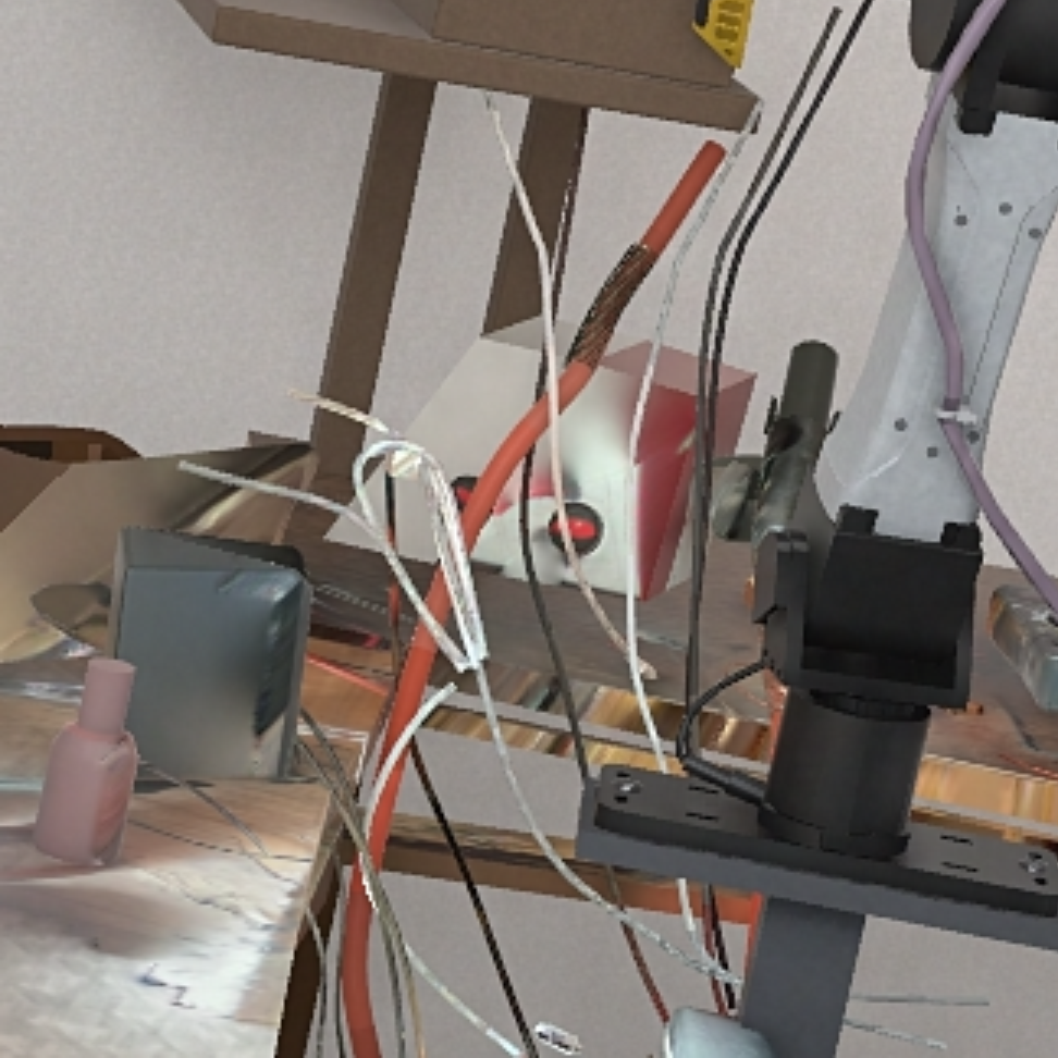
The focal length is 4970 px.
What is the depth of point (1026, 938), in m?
2.075
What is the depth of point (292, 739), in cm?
206.9
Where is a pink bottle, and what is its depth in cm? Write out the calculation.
Pixel: (83, 762)
Endpoints: (73, 861), (113, 659)
Apparent span = √((113 − 73)² + (861 − 659)²) = 206 px
Real span ≈ 7.8 cm
Depth = focal length × real span / apparent span = 4970 × 7.8 / 206 = 188.2 cm
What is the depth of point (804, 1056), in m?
2.098
